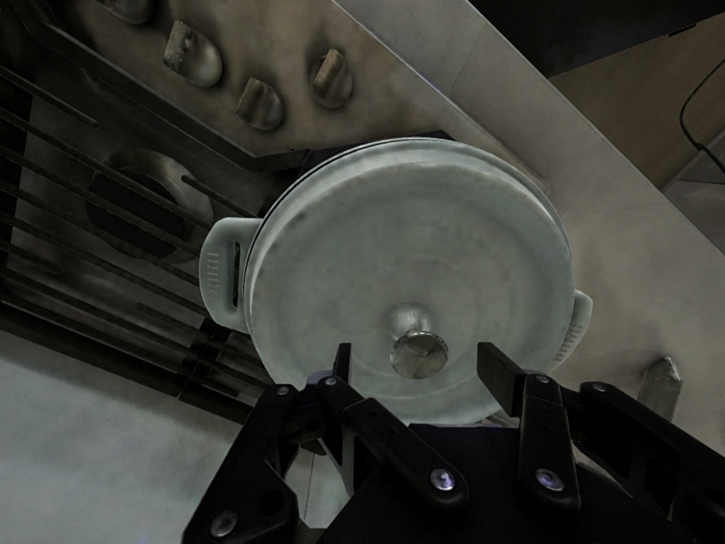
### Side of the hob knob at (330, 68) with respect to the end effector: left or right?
left

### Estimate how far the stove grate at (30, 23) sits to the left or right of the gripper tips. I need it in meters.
0.297 m left

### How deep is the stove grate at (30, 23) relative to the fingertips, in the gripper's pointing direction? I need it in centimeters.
9.6 cm

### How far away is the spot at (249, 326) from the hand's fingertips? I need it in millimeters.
120 mm

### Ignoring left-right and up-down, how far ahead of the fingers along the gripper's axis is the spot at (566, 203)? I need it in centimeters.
18.0 cm

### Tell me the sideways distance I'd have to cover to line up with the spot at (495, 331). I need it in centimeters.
6.9 cm right

